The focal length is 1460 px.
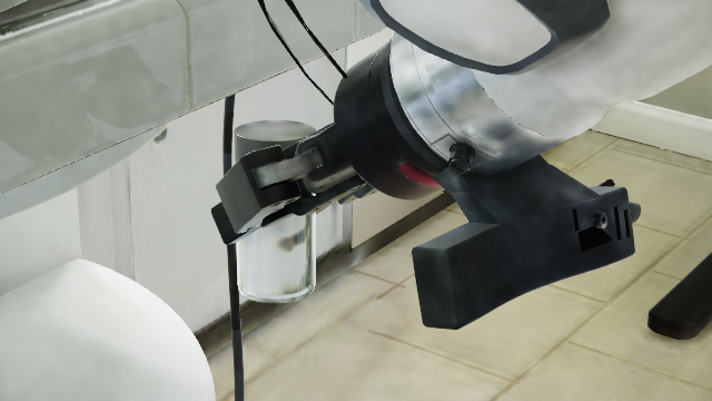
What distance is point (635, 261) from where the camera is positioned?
256.6 cm

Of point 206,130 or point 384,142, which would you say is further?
point 206,130

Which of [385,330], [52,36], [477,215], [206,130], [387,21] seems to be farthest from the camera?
[385,330]

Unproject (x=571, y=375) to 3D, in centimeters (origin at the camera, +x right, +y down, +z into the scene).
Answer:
(32.6, 26.5, 221.1)

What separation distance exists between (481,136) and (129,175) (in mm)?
1364

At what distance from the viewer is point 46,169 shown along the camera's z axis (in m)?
0.712

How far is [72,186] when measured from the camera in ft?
2.457

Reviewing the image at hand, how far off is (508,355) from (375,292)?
286mm

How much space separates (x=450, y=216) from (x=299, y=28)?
1.879 meters

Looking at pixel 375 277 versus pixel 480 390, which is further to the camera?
pixel 375 277

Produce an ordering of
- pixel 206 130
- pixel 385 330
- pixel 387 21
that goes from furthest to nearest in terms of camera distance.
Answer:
pixel 385 330 > pixel 206 130 > pixel 387 21

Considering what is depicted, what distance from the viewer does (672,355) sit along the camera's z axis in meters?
2.271

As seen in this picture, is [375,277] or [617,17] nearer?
[617,17]

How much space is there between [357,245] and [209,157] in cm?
51.8

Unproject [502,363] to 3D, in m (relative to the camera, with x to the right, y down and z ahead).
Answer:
(0.224, 0.250, 2.240)

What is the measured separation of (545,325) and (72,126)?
5.597 ft

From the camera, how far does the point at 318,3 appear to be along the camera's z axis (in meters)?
0.865

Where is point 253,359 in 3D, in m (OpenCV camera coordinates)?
(-0.158, 0.243, 2.238)

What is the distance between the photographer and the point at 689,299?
2382mm

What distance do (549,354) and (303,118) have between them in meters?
0.528

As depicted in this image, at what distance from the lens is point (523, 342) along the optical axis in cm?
230.0

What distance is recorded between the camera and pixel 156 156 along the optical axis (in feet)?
6.466

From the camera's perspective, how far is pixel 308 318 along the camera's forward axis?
2358 mm
